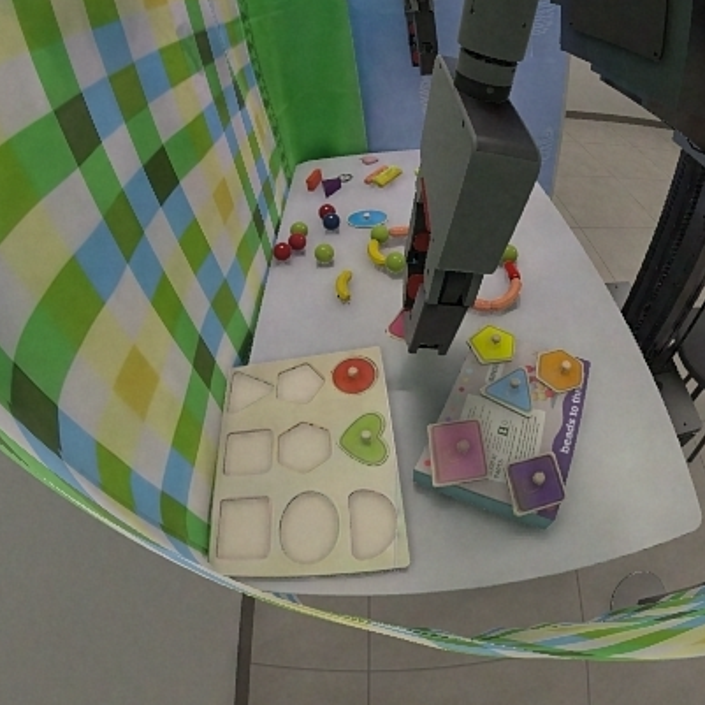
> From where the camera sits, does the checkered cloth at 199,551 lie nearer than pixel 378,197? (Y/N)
Y
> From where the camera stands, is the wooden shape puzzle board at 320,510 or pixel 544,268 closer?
wooden shape puzzle board at 320,510
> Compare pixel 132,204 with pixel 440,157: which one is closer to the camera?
pixel 440,157
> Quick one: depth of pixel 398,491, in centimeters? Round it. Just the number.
43
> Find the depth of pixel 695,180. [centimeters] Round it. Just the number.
52
